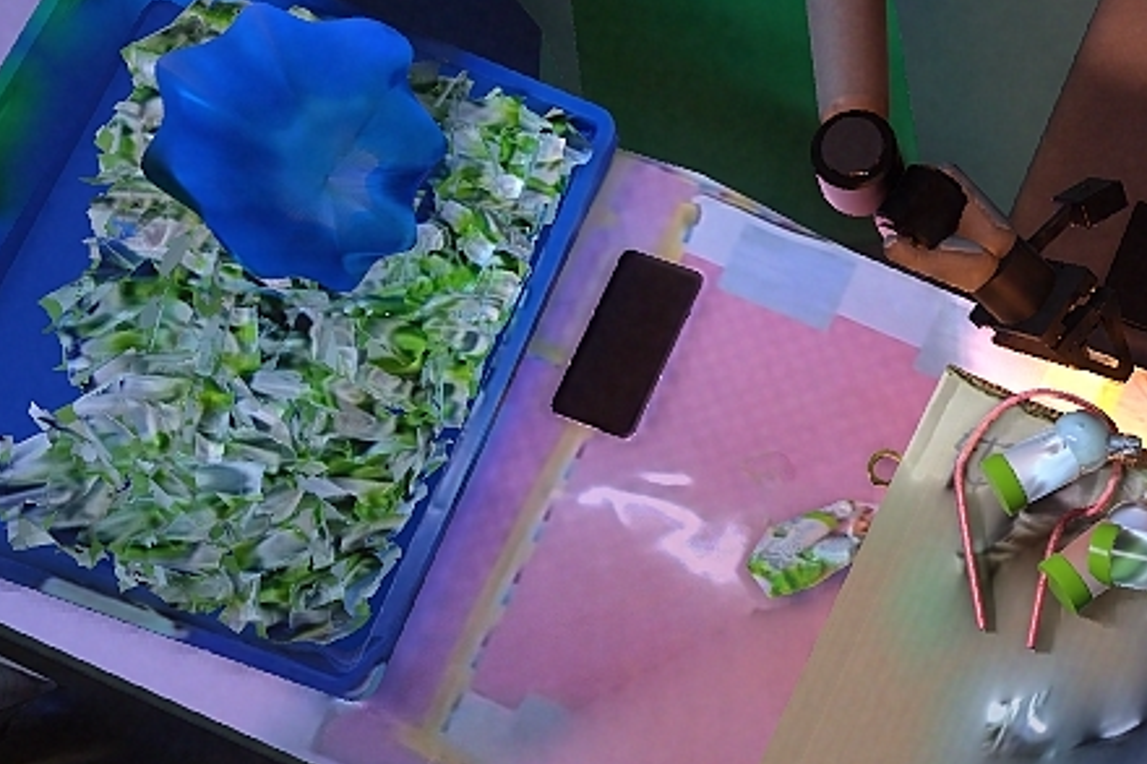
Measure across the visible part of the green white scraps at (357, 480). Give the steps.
Real size ~ 5.4 cm
Opposite edges: (328, 471), (388, 491)
Apparent size = sqrt((388 - 328)**2 + (491 - 471)**2) = 63 px
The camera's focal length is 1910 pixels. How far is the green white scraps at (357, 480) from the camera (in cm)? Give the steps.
Distance = focal length * real size / apparent size = 1910 * 5.4 / 63 = 163.7 cm
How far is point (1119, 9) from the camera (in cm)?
233.7
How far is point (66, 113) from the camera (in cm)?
176.8
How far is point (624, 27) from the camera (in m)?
2.233
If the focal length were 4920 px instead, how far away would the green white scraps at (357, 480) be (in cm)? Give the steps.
Distance = focal length * real size / apparent size = 4920 * 5.4 / 63 = 421.7 cm
